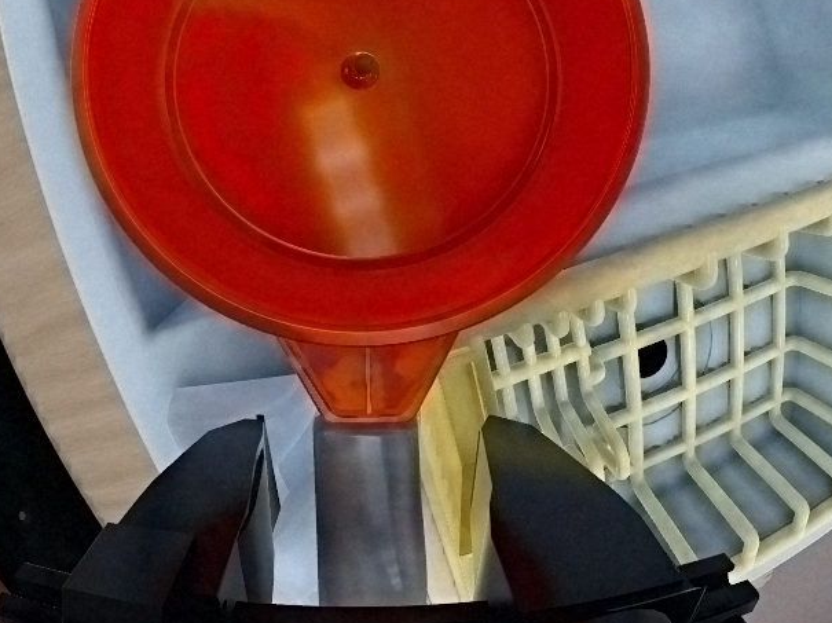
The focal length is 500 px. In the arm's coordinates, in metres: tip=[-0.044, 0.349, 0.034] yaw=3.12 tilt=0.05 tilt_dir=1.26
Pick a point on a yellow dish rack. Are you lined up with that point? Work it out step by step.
Yellow dish rack: pixel (451, 559)
Where the gripper would land: (376, 434)
Gap right in the image ≈ 0.020 m
Gap up in the image ≈ -0.039 m
Image right, in the arm's axes = (cos(yaw), sin(yaw)) = (cos(3.12), sin(3.12)) = (-1.000, 0.022)
Image up, in the arm's axes = (-sin(yaw), cos(yaw)) = (-0.022, -1.000)
Move = gap right × image right + gap up × image up = 0.020 × (-1.000, 0.022) + (-0.039) × (-0.022, -1.000) = (-0.019, 0.039) m
Target = tip + move = (-0.044, 0.349) + (-0.019, 0.039) = (-0.063, 0.388) m
Distance to move = √((-0.019)² + 0.039²) = 0.043 m
Lined up (within 0.02 m)? 0.043 ≥ 0.02, so no
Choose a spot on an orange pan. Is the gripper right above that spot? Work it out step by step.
Orange pan: pixel (384, 66)
Where the gripper would land: (376, 434)
Gap right in the image ≈ 0.000 m
Gap up in the image ≈ 0.076 m
Image right, in the arm's axes = (cos(yaw), sin(yaw)) = (cos(3.12), sin(3.12)) = (-1.000, 0.022)
Image up, in the arm's axes = (-sin(yaw), cos(yaw)) = (-0.022, -1.000)
Move = gap right × image right + gap up × image up = 0.000 × (-1.000, 0.022) + 0.076 × (-0.022, -1.000) = (-0.002, -0.076) m
Target = tip + move = (-0.044, 0.349) + (-0.002, -0.076) = (-0.046, 0.273) m
Distance to move = √((-0.002)² + (-0.076)²) = 0.076 m
Lined up (within 0.02 m)? 0.076 ≥ 0.02, so no
